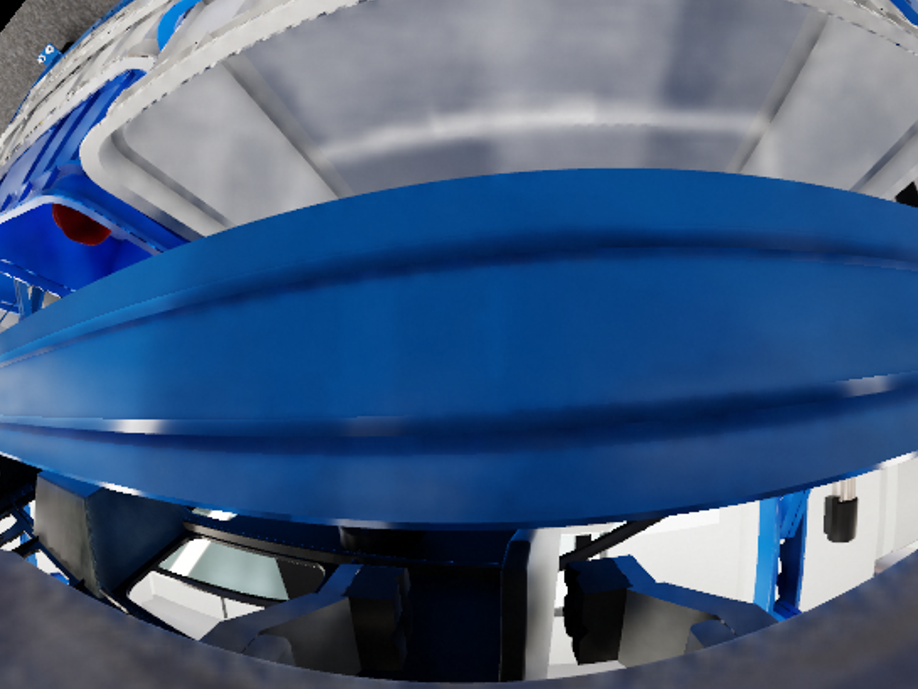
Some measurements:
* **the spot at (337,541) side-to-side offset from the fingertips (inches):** 2 left
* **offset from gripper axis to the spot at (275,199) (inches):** 7 left and 8 up
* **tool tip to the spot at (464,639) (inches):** 1
